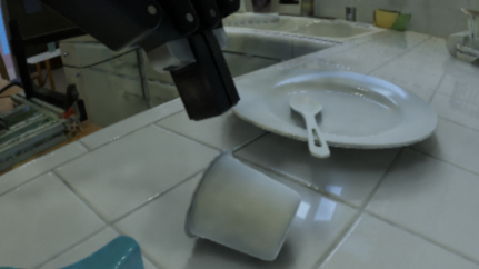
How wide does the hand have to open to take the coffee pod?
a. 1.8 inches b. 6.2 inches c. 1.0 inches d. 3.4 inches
a. 1.8 inches
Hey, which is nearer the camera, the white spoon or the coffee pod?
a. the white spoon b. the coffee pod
b. the coffee pod
